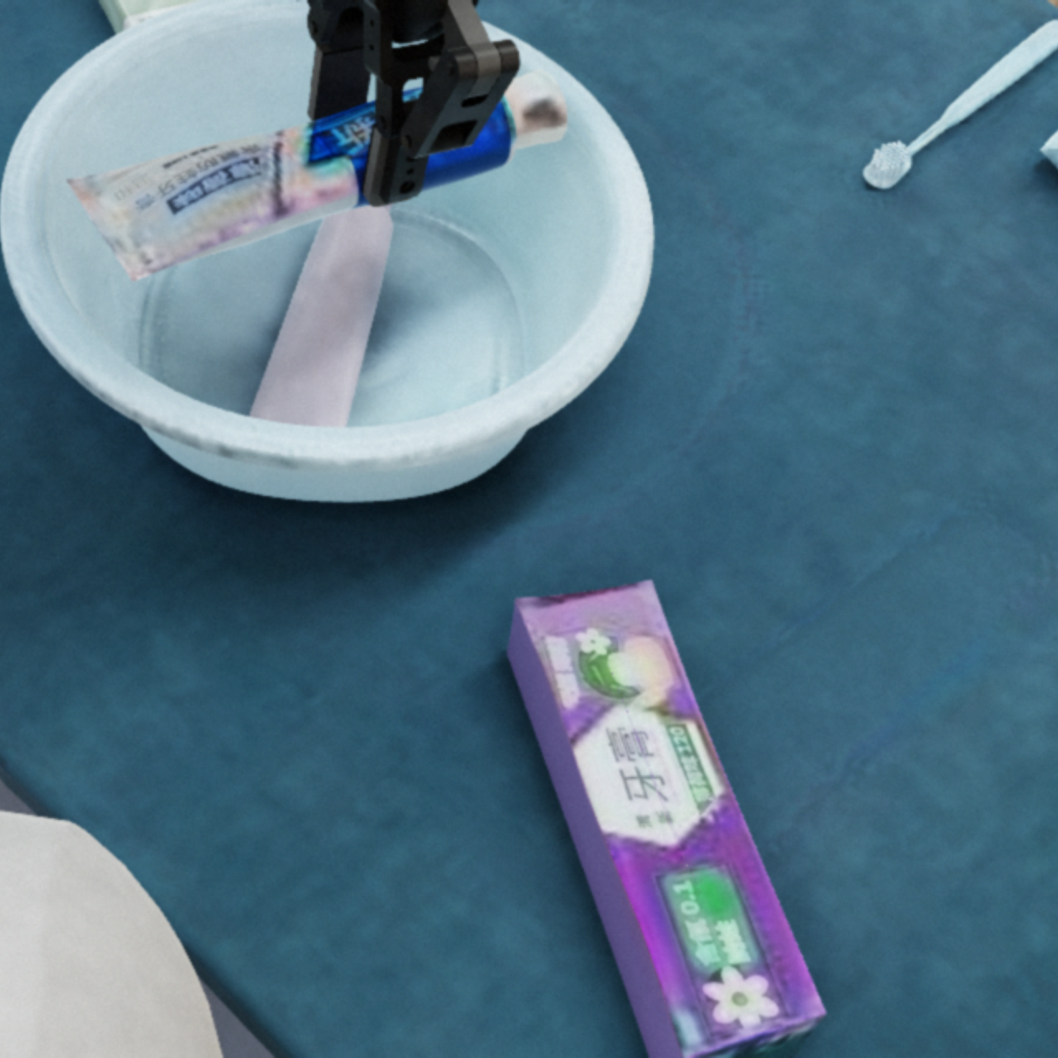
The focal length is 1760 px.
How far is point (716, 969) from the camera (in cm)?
60.5
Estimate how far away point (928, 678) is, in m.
0.732
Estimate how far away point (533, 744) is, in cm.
68.6
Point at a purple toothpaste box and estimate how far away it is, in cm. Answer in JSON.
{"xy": [706, 964], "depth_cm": 60.6}
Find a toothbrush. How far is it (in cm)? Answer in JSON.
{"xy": [1012, 66], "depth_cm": 94.9}
